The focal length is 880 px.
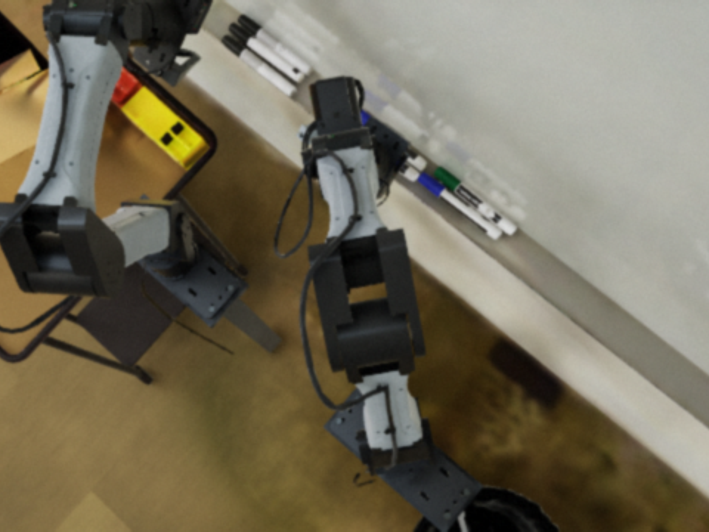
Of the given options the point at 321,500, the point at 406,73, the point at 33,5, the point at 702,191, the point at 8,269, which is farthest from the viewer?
the point at 33,5

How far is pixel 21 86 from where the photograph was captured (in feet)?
4.164

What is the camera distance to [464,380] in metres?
1.984

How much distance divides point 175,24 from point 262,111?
896mm

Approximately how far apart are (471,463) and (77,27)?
4.495 ft

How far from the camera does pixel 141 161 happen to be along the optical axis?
4.518 feet

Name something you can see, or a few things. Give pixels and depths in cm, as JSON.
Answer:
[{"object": "yellow slotted block", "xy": [192, 145], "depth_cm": 133.3}, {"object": "black marker", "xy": [296, 61], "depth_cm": 129.6}, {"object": "green marker", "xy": [473, 200], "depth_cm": 122.8}]

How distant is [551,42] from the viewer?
2.464 feet

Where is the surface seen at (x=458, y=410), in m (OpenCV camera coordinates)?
(0.233, 0.322, 1.970)

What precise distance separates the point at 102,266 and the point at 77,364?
129.1cm

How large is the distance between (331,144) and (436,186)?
29.1 centimetres

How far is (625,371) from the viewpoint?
1.531 metres

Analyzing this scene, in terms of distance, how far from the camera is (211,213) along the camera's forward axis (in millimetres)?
2117

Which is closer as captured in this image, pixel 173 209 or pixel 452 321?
pixel 173 209

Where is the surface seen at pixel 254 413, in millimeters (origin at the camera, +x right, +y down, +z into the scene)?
(-227, 335, 2000)

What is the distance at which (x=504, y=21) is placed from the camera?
78.0 cm

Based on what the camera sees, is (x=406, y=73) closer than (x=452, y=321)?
Yes

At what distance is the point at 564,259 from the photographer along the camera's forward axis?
1.201 m
